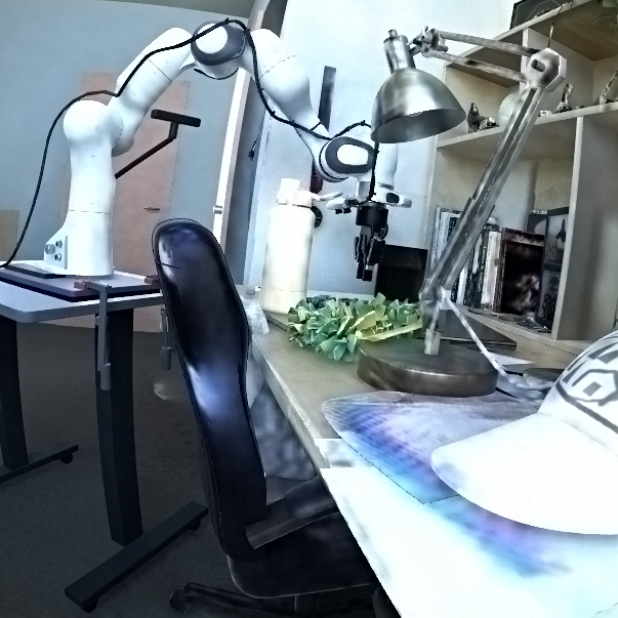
1000mm: is the cream water bottle seen at [295, 241] farther than that from the camera? Write 1 for yes and 0 for no.

0

Depth reading at the spot at [239, 280]? (in millimetres)

Approximately 2654mm.

Find the distance between the black office chair seen at [304, 547] and the camera. (in millimetres)

Approximately 568mm.

Distance, the spot at [445, 265] to the spot at [512, 33]? (in millimetres)

Approximately 842mm.

Which of the spot at [236, 329] and the white baseball cap seen at [570, 467] is at the greater distance from the camera?

The spot at [236, 329].

If you stretched a string from the cream water bottle seen at [295, 241] straight to the spot at [239, 280], how long would it be? (in millimetres)

Approximately 1827mm.

Is the spot at [275, 561] nearer the camera than the spot at [534, 173] is? Write 1 for yes and 0 for no.

1

Compute the norm of the vector from the white baseball cap seen at [570, 467] to the black office chair seen at [304, 547]. (in millimetres)

Approximately 445mm.

